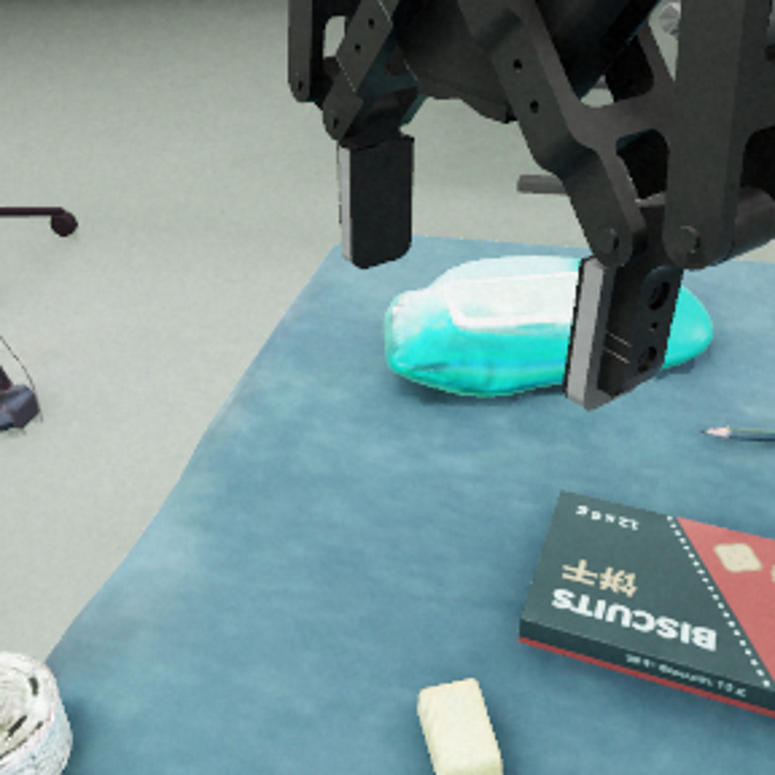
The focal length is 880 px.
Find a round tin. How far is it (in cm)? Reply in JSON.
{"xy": [55, 760], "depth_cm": 36.0}
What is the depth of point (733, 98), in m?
0.14
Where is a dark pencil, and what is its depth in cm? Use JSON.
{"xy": [762, 434], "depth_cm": 53.0}
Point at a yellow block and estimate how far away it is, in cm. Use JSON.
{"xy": [448, 746], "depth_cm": 35.2}
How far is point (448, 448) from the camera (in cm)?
54.1
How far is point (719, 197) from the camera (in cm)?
15.3
